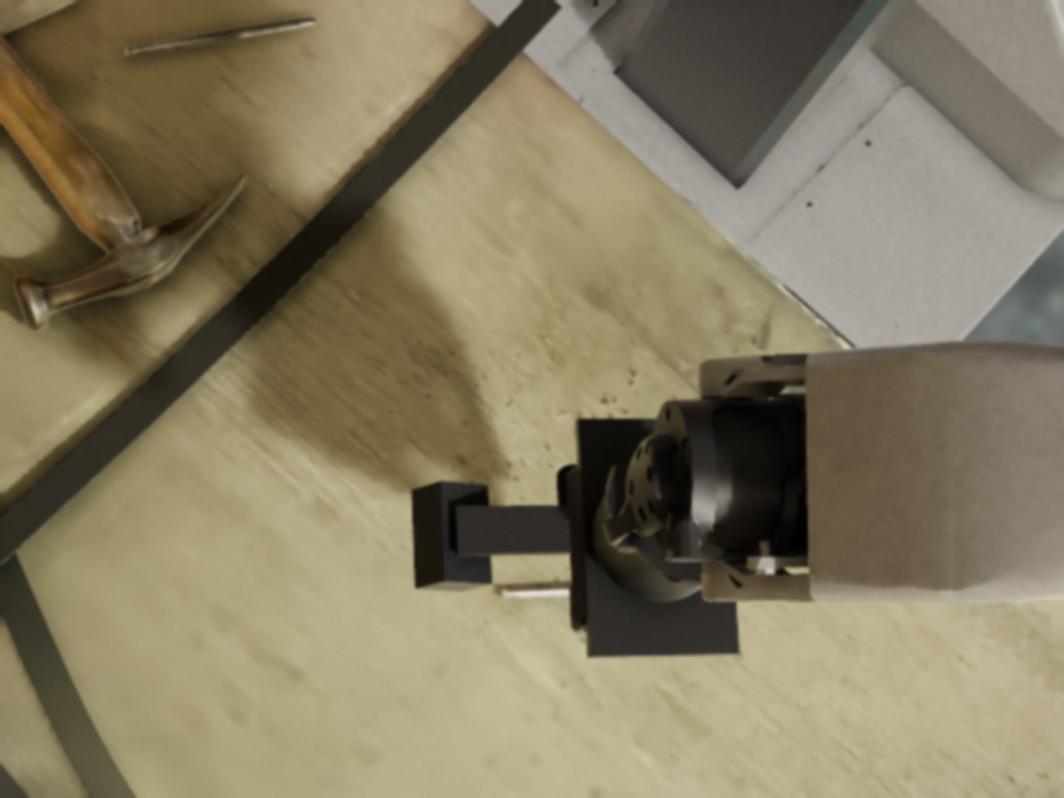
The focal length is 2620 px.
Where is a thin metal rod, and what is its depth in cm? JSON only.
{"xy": [127, 50], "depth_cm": 127.2}
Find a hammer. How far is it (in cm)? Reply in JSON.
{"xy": [49, 127], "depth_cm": 123.4}
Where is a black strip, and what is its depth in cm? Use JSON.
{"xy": [72, 484], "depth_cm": 122.0}
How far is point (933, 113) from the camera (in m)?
1.894
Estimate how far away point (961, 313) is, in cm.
186.5
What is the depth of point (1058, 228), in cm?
189.0
